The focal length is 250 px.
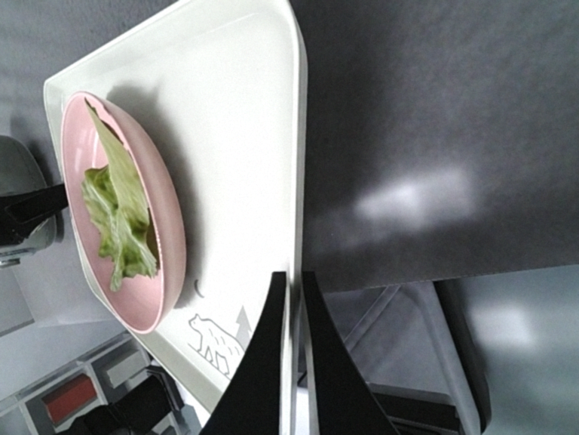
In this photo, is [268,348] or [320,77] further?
[320,77]

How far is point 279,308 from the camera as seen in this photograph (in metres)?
0.099

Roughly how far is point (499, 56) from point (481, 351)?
115.2 centimetres

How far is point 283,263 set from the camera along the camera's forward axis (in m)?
0.132

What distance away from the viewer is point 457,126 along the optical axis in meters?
0.125

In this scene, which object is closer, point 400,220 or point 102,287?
point 400,220

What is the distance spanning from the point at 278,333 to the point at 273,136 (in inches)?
3.35

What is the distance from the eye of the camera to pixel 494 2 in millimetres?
108

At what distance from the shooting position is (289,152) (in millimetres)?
115

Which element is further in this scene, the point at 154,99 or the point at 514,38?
the point at 154,99

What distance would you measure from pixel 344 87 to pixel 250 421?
0.162 metres

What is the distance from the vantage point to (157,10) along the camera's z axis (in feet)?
0.724

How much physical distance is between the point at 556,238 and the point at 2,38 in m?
0.805

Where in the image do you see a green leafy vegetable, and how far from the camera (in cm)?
(122, 235), 22.8 cm

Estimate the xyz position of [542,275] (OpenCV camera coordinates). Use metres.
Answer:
(0.776, 0.177, 0.767)

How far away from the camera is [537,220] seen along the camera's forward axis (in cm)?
11.7

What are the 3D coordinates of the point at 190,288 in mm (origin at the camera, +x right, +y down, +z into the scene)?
(-80, 58, 203)

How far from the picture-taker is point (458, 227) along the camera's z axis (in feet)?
0.444
